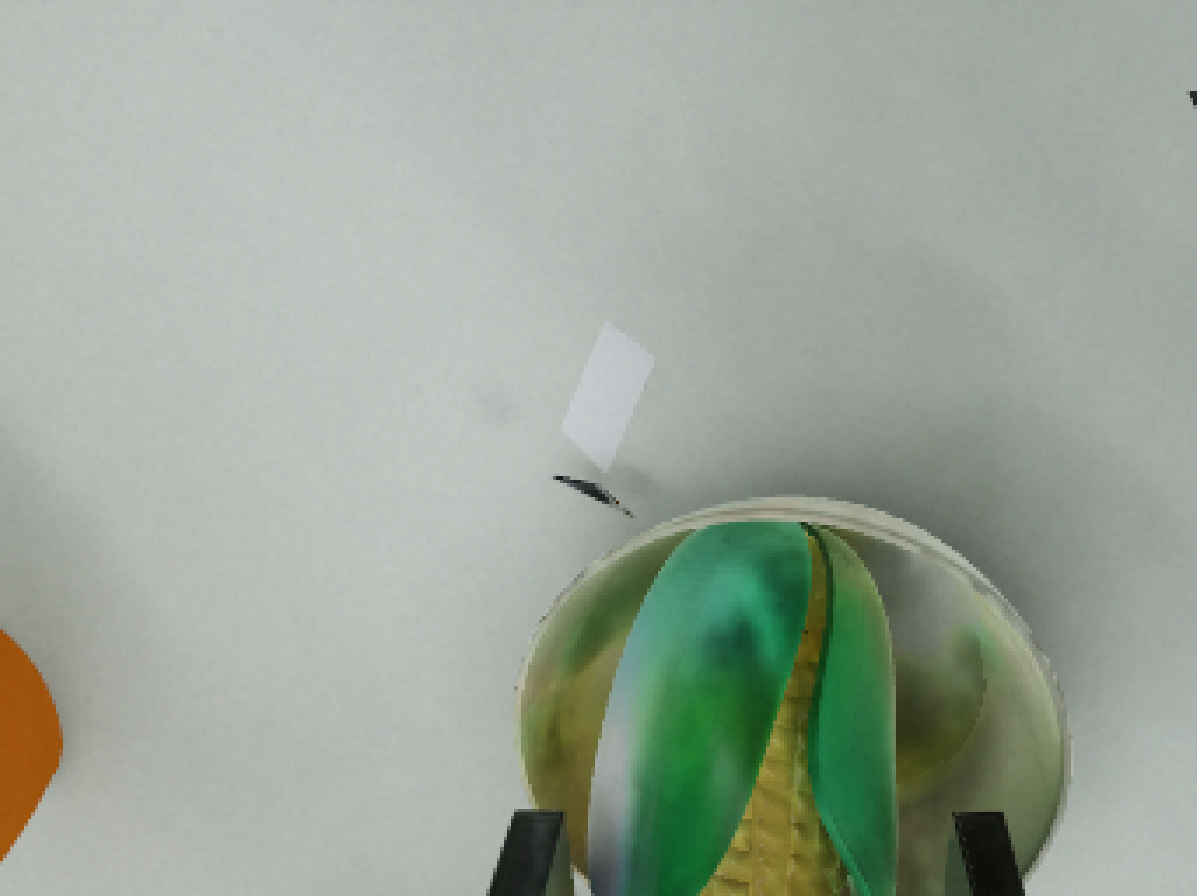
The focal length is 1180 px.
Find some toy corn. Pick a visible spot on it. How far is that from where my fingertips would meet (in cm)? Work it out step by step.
Where the fingertips would meet: at (758, 856), depth ~ 15.8 cm
Toy corn: at (694, 726), depth ~ 14.6 cm
Forward = object depth - fingertip depth = 14.6 - 15.8 = -1.2 cm
Right of the fingertips ~ -0.8 cm
Down from the fingertips ~ -2.1 cm
Straight-line distance = sqrt(forward**2 + right**2 + down**2) = sqrt((-1.2)**2 + (-0.8)**2 + (-2.1)**2) = 2.5 cm
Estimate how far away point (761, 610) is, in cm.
15.4
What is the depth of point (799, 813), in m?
0.153
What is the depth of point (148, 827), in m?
0.251
